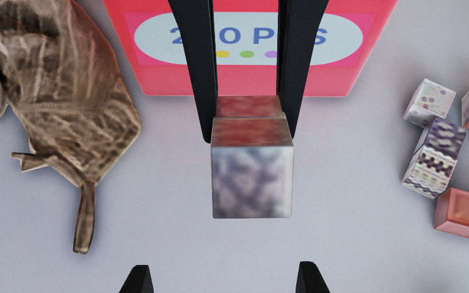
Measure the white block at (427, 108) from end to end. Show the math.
Actual span ≈ 2.8 cm
Opposite edges: (420, 126), (439, 84)
Apparent span = sqrt((439 - 420)^2 + (126 - 84)^2) = 46 px
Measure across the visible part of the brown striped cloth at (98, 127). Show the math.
Actual span ≈ 6.9 cm
Opposite edges: (24, 127), (141, 127)
Apparent span = 141 - 24 = 117 px
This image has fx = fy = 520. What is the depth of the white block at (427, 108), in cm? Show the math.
Depth = focal length * actual span / apparent span = 520 * 2.8 / 46 = 31.7 cm
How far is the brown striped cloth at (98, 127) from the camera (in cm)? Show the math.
Depth = focal length * actual span / apparent span = 520 * 6.9 / 117 = 30.7 cm
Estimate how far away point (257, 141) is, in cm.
12.7
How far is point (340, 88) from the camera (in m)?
0.316
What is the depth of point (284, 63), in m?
0.142
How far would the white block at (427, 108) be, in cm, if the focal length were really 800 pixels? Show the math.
Depth = focal length * actual span / apparent span = 800 * 2.8 / 46 = 48.7 cm
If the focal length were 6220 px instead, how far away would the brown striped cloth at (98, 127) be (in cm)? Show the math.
Depth = focal length * actual span / apparent span = 6220 * 6.9 / 117 = 366.8 cm
